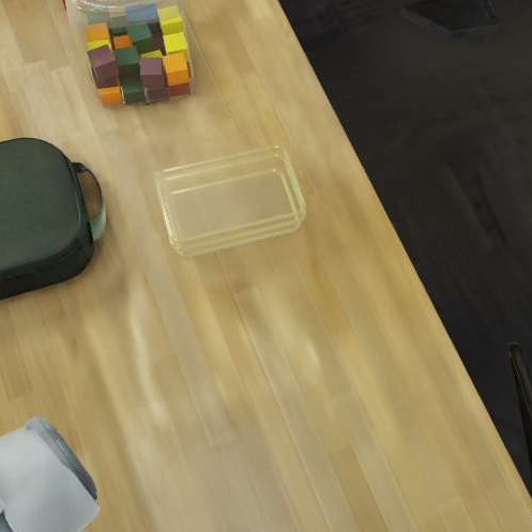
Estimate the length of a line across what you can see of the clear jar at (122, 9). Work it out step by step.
Real size ≈ 11.8 cm
Opposite edges: (68, 18), (181, 0)
Size in pixels = √((181 − 68)² + (18 − 0)²) = 114 px
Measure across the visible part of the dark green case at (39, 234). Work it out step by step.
Real size ≈ 16.3 cm
Opposite edges: (39, 139), (39, 289)
Size in pixels = 289 − 139 = 150 px
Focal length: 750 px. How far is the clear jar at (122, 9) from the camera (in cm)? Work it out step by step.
Distance from the camera = focal length × real size / size in pixels = 750 × 11.8 / 114 = 77.6 cm
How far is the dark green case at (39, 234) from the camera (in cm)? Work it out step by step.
Distance from the camera = focal length × real size / size in pixels = 750 × 16.3 / 150 = 81.5 cm
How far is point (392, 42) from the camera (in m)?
1.918
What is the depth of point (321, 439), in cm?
78.4
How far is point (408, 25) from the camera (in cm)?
194.3
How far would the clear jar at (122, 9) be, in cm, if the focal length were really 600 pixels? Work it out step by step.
Distance from the camera = focal length × real size / size in pixels = 600 × 11.8 / 114 = 62.1 cm
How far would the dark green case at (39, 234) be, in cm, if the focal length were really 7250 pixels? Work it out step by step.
Distance from the camera = focal length × real size / size in pixels = 7250 × 16.3 / 150 = 787.8 cm
